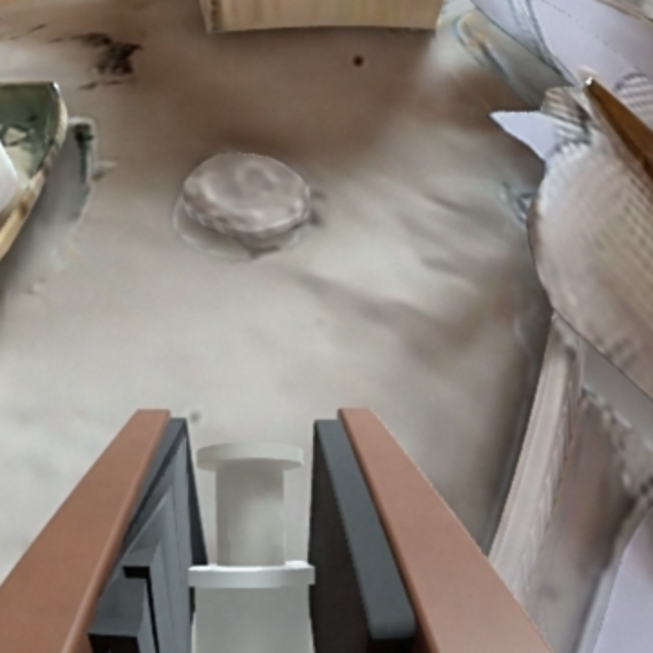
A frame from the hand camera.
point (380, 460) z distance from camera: 5 cm.
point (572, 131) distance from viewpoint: 14 cm.
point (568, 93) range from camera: 15 cm.
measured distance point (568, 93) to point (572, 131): 2 cm.
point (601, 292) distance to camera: 12 cm.
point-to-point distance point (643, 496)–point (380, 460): 11 cm.
